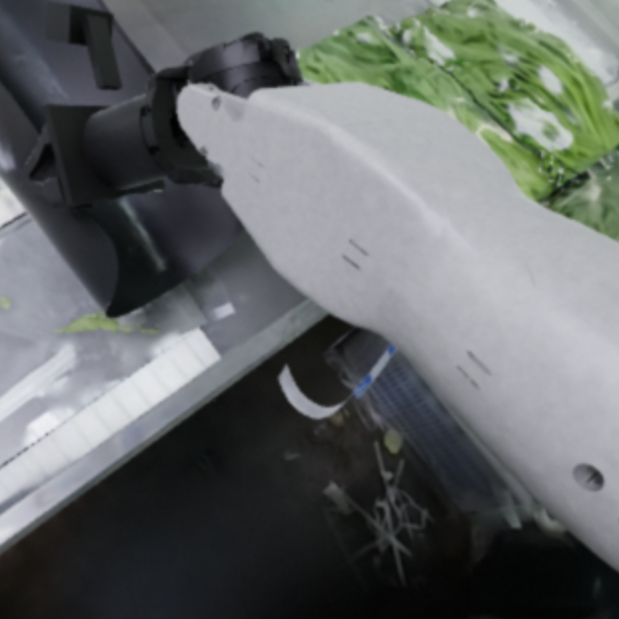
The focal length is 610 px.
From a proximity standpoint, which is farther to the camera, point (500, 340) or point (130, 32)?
point (130, 32)

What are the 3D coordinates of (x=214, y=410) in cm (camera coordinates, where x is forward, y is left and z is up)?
(139.3, 22.6, -23.0)

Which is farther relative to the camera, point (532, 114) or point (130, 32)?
point (532, 114)

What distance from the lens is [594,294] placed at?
24.3 cm

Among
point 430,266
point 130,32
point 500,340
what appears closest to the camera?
point 500,340

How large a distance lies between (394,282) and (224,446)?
1156 mm

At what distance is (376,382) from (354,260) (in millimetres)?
1175

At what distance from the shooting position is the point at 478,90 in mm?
864

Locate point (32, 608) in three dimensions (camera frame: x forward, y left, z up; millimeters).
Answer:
(1106, 529, -567)

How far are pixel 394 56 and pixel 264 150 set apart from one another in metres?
0.569

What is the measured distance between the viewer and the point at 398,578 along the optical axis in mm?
1411

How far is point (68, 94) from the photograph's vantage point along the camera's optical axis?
1.980ft

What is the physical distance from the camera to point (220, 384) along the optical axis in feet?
1.909

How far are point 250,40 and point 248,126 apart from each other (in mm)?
63

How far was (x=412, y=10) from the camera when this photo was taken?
967 millimetres

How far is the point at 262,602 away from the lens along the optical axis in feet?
4.189

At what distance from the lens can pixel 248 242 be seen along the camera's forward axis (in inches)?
27.43
